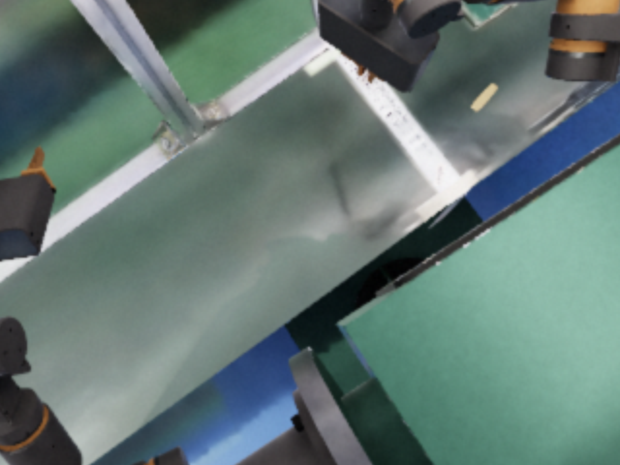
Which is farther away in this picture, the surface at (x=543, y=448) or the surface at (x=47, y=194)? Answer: The surface at (x=47, y=194) is further.
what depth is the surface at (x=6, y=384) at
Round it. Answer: Depth: 53 cm.
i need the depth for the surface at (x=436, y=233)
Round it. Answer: Close to 128 cm.
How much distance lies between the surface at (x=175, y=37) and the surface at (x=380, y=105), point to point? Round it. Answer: Best guess: 34 cm.
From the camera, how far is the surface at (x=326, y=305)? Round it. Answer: The surface at (x=326, y=305) sits about 126 cm away.
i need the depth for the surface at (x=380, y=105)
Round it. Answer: Its depth is about 82 cm.
